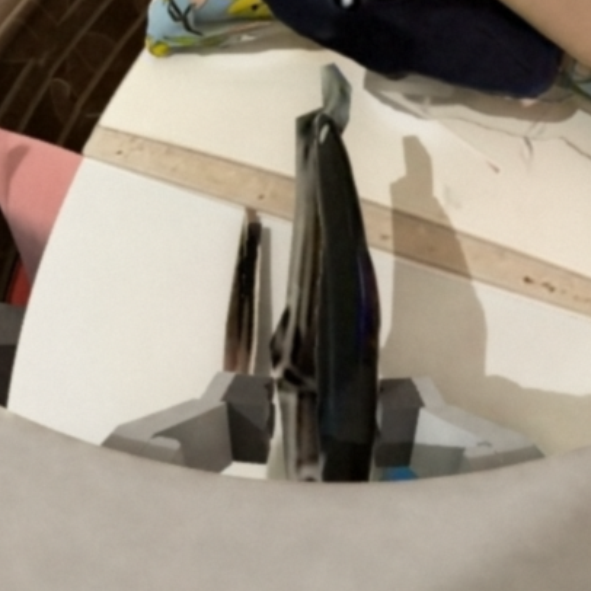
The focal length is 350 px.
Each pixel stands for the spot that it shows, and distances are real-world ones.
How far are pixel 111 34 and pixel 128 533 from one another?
1050 mm

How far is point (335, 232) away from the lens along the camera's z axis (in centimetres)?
8.4

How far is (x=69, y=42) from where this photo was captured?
21.86 inches

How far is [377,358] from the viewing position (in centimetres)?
7.8

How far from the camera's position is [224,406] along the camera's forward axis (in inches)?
2.92

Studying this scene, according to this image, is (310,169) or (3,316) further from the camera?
(3,316)

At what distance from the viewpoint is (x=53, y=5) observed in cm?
44.6

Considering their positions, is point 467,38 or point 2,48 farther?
point 2,48

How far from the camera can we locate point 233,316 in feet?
0.43

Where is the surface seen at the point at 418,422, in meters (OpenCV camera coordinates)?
(0.026, 0.029, 0.072)

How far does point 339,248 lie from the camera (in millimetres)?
83

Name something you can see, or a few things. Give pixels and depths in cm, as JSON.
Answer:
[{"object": "tweezers", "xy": [248, 275], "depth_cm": 12.9}]

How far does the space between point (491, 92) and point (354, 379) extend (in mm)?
120

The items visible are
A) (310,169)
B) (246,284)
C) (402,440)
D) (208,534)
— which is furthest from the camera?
(246,284)

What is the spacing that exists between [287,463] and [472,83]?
0.14 m

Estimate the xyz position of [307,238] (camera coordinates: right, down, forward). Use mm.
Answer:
(3, -15, 94)

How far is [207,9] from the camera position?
0.12 meters

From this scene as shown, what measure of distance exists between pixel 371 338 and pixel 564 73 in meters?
0.16
